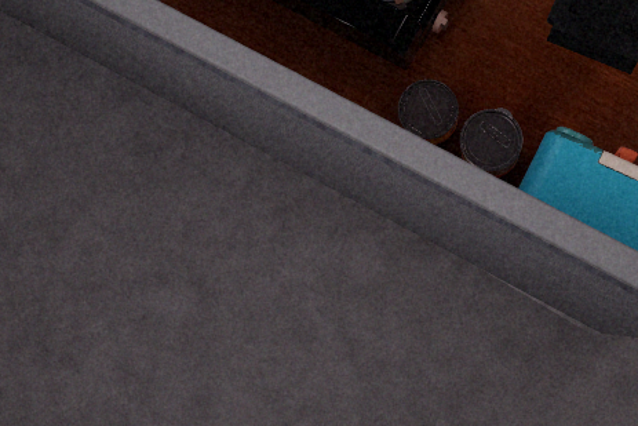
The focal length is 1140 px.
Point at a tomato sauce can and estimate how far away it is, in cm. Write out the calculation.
Position in the image: (487, 156)
Edge pixels: (463, 126), (519, 154)
Size in the image = sqrt((519 - 463)^2 + (154 - 126)^2) = 63 px
Physical size ≈ 6.8 cm
Depth = focal length * physical size / size in the image = 1140 * 6.8 / 63 = 123.0 cm
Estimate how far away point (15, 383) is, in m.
2.106
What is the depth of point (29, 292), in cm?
212.7
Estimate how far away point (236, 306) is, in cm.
208.5
